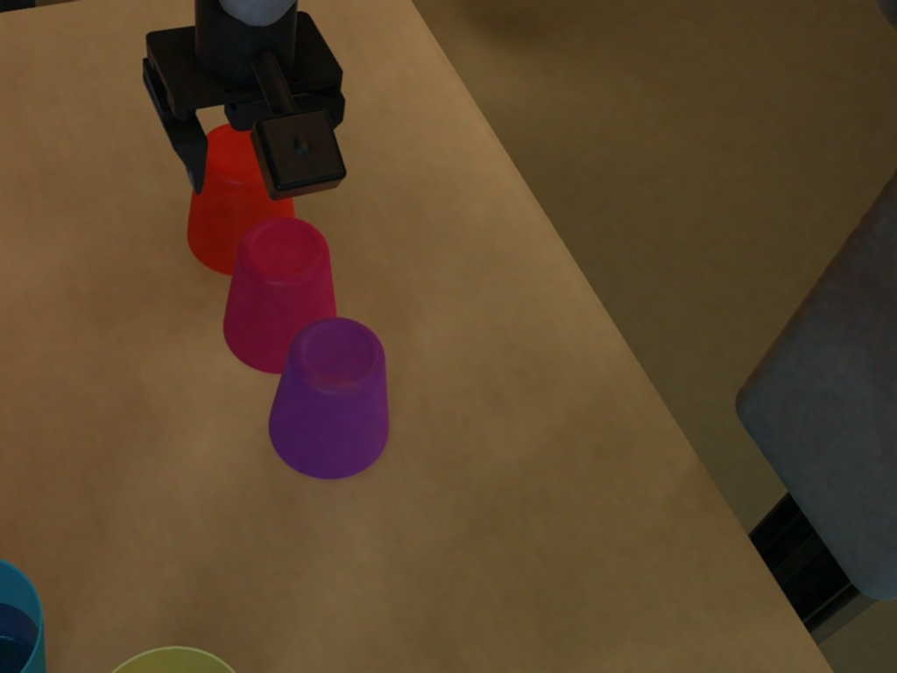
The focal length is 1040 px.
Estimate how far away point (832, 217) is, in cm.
193.1
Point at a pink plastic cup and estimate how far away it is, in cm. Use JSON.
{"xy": [270, 284], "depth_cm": 62.4}
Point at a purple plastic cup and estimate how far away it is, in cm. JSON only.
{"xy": [313, 422], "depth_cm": 60.6}
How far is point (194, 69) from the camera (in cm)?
59.7
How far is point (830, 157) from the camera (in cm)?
202.8
